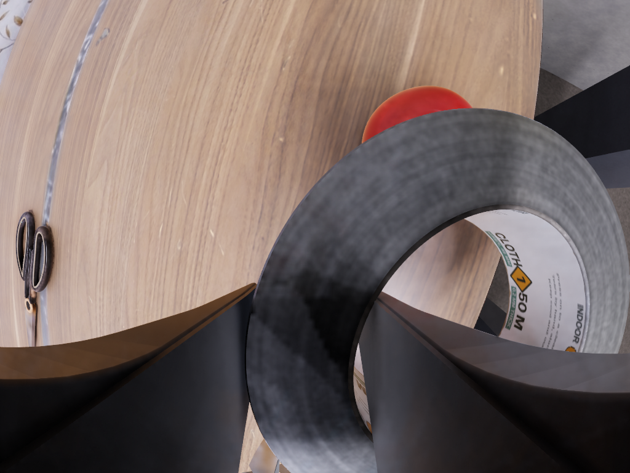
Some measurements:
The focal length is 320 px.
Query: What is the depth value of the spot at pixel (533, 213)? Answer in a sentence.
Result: The depth is 7.1 cm.
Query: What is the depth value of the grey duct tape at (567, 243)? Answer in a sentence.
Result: The depth is 7.4 cm.
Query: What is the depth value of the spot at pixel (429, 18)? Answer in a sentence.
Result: The depth is 20.5 cm.
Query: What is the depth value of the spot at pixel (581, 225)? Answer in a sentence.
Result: The depth is 7.2 cm.
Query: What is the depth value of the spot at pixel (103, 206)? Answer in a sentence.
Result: The depth is 27.2 cm.
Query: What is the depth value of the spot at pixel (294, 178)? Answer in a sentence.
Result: The depth is 23.6 cm.
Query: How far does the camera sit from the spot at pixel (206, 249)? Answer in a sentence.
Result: It's about 25.4 cm away.
